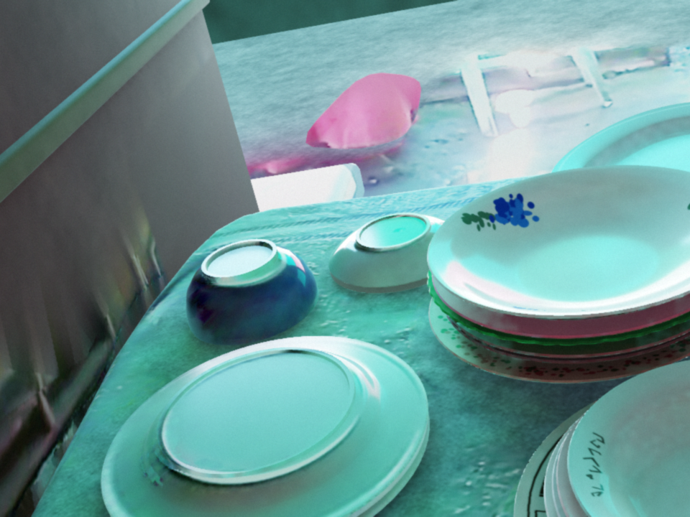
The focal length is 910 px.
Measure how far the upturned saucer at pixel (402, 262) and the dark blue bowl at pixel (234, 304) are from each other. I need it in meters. 0.160 metres
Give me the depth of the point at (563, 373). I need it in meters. 0.642 metres
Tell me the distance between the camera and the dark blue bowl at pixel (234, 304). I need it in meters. 0.811 metres
